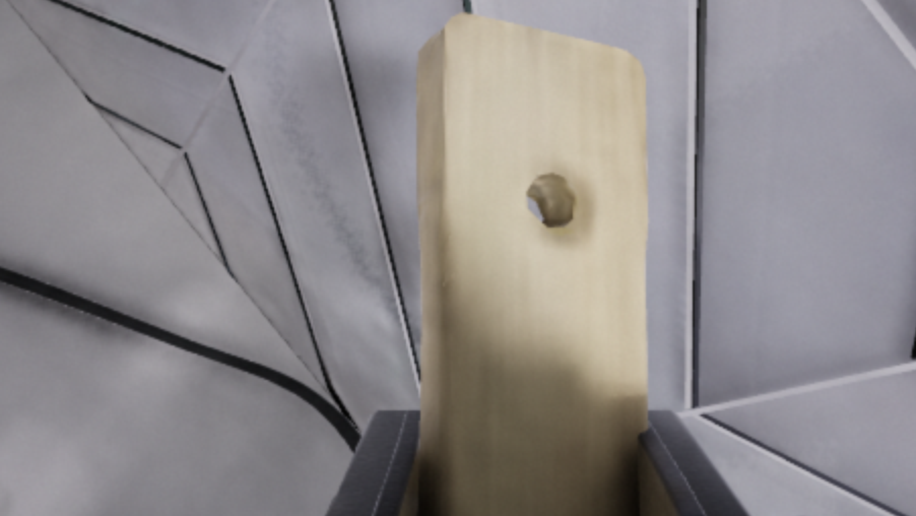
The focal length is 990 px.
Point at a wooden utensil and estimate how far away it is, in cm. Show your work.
Pixel: (555, 354)
Edges: (420, 281), (645, 281)
Size in pixels = 645 − 420 = 225 px
Physical size ≈ 2.3 cm
Distance = focal length × physical size ÷ size in pixels = 990 × 2.3 ÷ 225 = 10.1 cm
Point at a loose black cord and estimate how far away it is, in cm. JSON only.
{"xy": [228, 358], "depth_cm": 34.9}
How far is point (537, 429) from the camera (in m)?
0.092
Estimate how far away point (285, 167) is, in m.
0.316
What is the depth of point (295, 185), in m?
0.318
